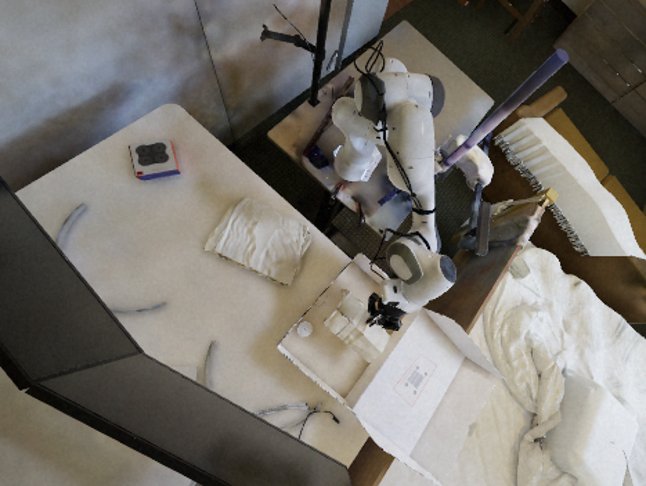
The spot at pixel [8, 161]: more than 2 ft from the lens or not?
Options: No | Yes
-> Yes
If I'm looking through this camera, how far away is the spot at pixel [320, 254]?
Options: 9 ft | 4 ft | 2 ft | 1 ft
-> 4 ft
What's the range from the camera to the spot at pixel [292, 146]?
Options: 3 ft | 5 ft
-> 5 ft
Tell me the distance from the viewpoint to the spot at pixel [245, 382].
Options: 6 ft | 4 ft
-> 4 ft
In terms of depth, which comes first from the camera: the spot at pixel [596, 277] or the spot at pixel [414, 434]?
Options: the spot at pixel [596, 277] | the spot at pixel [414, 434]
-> the spot at pixel [414, 434]
